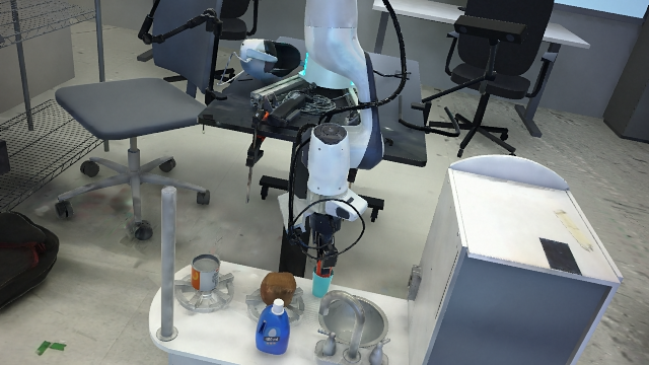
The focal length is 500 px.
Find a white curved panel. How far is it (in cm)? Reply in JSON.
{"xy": [487, 164], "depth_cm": 103.9}
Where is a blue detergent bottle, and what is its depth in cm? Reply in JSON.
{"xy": [266, 338], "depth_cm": 100.9}
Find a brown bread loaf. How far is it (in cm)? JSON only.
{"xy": [278, 289], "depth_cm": 109.3}
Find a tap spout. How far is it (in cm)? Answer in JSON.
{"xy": [359, 320], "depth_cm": 98.5}
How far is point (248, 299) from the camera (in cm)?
112.9
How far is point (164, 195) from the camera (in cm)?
86.0
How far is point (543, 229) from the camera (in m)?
0.89
